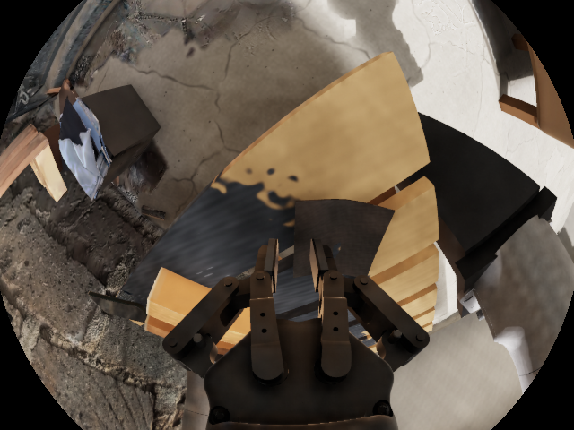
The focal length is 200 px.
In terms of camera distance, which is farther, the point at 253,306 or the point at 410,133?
the point at 410,133

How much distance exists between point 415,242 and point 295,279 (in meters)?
0.134

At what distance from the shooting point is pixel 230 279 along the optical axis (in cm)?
11.1

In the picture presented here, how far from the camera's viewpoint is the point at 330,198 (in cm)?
14.9

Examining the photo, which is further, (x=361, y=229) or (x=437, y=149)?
(x=437, y=149)

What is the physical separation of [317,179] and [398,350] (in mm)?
117

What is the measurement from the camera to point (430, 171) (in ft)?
0.828

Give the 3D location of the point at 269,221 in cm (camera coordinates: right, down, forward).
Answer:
(-1.4, 0.5, 16.3)

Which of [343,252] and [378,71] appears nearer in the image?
[378,71]

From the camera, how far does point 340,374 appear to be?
0.058 m

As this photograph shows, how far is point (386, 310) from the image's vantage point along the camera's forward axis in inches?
3.59

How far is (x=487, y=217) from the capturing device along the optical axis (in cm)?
15.1

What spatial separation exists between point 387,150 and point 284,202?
0.273 feet

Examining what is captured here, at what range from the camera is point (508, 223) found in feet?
0.430

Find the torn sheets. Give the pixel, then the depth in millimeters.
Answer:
(75,124), 231 millimeters

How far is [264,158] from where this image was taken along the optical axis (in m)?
0.130

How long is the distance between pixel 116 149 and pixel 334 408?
0.519 meters

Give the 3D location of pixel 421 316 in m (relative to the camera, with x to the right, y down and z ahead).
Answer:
(0.279, 0.212, 0.325)

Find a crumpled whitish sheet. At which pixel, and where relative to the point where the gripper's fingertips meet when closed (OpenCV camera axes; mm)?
(79, 154), offset (-456, -161, 110)
